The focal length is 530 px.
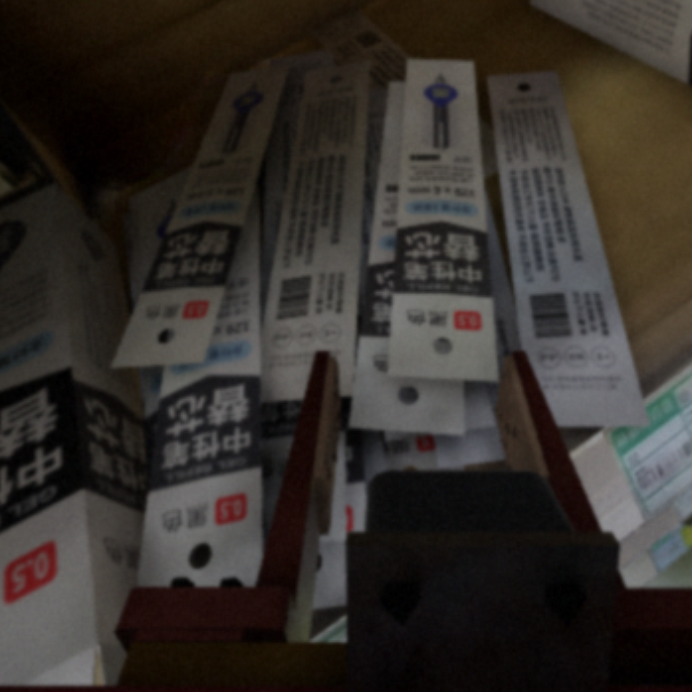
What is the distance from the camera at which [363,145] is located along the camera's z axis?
9.02 inches

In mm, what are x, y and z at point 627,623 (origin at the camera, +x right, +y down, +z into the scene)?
(43, 41, 81)

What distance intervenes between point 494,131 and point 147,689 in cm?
23.4

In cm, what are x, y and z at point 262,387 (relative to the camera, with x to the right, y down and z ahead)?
(-2.6, 1.2, 18.1)

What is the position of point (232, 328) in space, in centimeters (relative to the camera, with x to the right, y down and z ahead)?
(-3.8, -0.9, 19.2)

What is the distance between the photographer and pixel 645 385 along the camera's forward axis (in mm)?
166

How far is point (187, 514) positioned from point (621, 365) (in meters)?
0.140

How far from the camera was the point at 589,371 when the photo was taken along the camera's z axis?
16.7 cm

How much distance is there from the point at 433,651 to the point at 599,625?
0.056ft

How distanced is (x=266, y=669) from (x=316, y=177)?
7.37 inches

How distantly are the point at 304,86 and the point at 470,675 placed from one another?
0.886ft

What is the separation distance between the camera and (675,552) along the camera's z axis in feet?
1.986

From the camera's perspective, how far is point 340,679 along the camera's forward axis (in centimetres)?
8.0

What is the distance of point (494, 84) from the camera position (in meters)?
0.250

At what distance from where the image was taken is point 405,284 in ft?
0.609

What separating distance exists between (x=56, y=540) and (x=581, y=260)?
187mm

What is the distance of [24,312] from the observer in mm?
202

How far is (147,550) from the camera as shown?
157 millimetres
